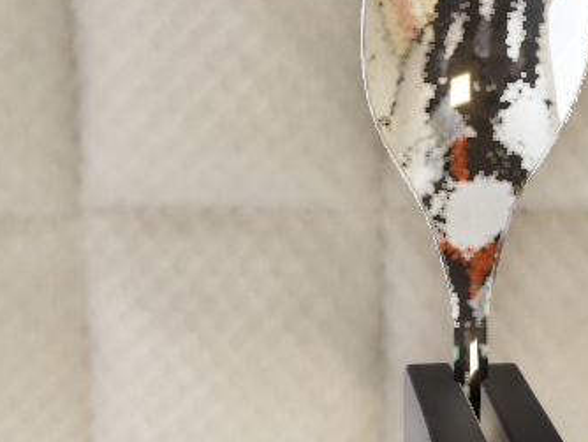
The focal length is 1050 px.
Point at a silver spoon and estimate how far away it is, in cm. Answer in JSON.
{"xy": [497, 83], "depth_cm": 15.6}
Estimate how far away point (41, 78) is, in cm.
18.0
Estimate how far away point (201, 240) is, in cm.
18.5
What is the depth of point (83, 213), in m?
0.19
